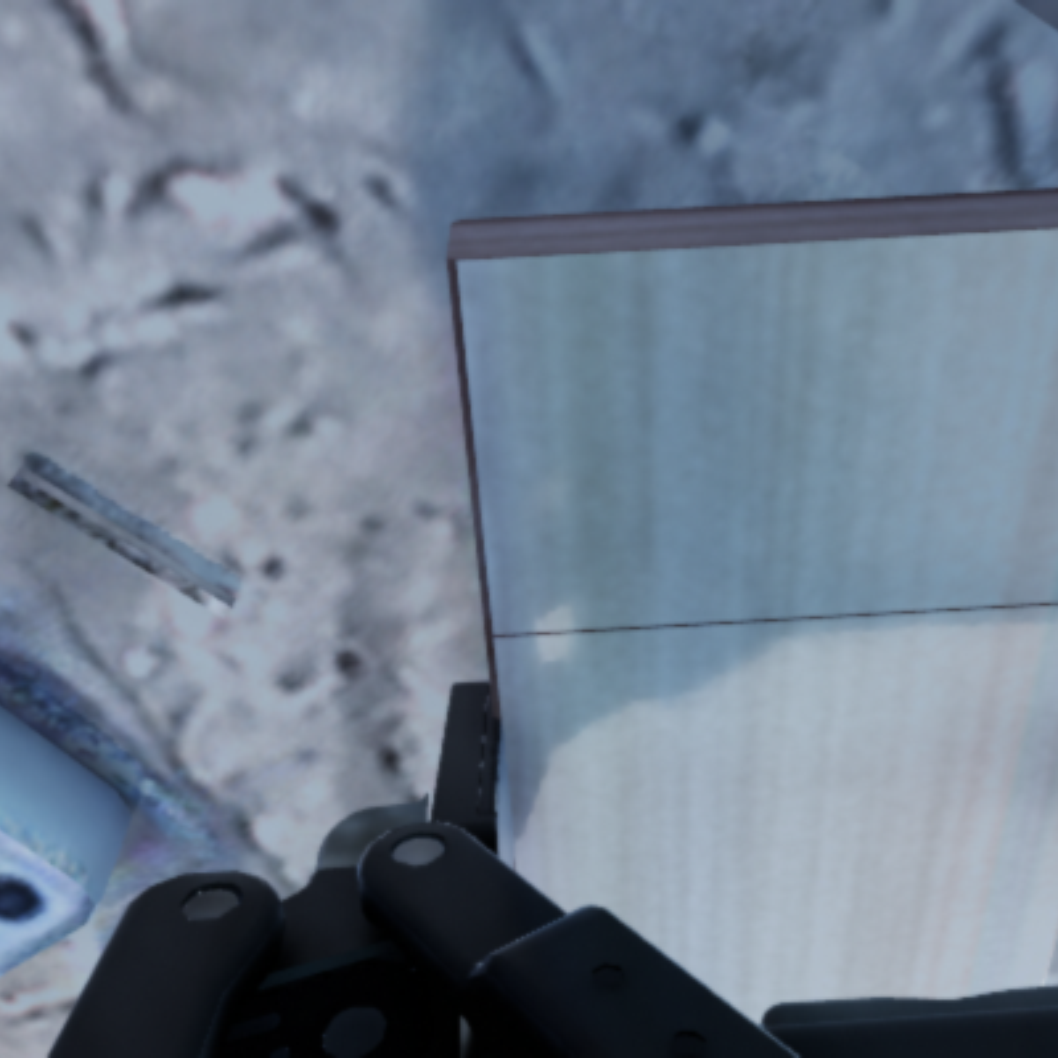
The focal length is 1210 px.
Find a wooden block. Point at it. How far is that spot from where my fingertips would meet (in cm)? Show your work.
Where the fingertips would meet: at (775, 699), depth ≈ 17.0 cm
Wooden block: at (689, 395), depth ≈ 12.2 cm
Forward = object depth − fingertip depth = 12.2 − 17.0 = -4.8 cm
Right of the fingertips ≈ -1.7 cm
Down from the fingertips ≈ -3.8 cm
Distance = √(forward² + right² + down²) = √((-4.8)² + (-1.7)² + (-3.8)²) = 6.4 cm
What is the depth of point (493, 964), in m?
0.092
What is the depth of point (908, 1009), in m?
0.095
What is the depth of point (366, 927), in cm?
11.2
